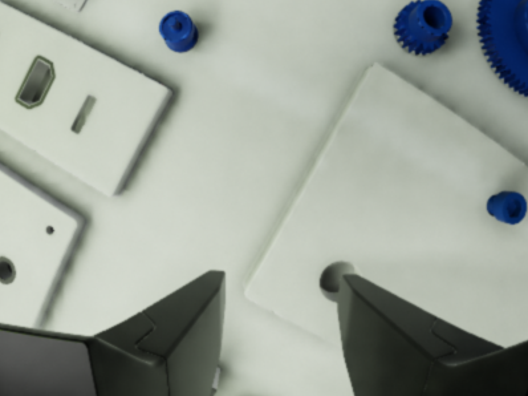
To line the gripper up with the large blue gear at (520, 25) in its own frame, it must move 0.082 m up.
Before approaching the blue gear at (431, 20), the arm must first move 0.066 m to the right and 0.080 m up.
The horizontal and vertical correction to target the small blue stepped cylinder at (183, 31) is 0.036 m to the left and 0.072 m up.
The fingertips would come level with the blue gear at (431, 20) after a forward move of 0.079 m.
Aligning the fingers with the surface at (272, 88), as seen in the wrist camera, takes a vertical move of 0.048 m up.
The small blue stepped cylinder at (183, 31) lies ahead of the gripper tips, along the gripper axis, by 0.072 m.
